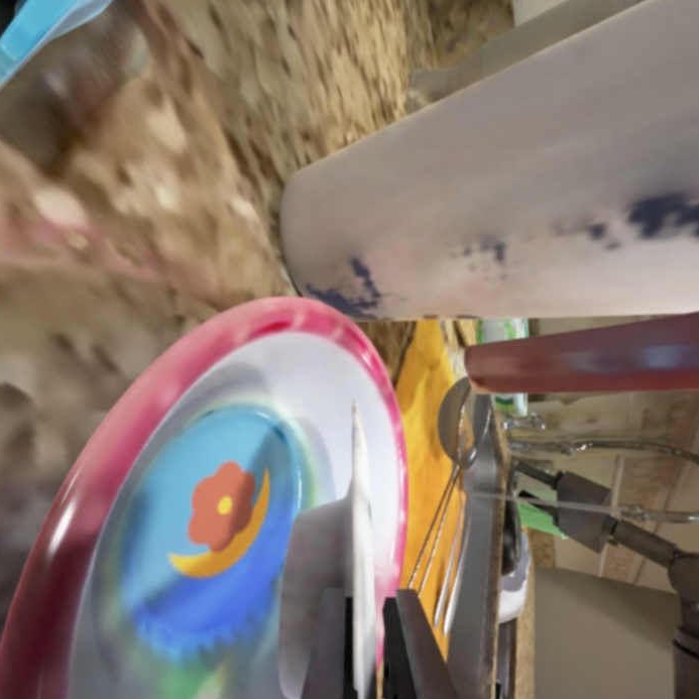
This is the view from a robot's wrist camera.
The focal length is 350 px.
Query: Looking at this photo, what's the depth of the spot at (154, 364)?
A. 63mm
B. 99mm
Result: A. 63mm
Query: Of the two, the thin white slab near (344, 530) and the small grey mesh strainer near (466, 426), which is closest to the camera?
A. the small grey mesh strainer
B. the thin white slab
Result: B. the thin white slab
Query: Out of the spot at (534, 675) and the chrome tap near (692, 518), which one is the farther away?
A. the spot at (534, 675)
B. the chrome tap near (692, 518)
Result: A. the spot at (534, 675)
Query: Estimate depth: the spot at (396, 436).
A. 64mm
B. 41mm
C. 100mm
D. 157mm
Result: D. 157mm
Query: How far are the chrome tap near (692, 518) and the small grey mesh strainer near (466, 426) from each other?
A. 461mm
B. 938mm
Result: A. 461mm
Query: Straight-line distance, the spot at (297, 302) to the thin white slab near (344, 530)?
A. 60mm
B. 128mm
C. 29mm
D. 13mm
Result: A. 60mm
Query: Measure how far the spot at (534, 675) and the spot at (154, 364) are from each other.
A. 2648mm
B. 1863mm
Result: B. 1863mm
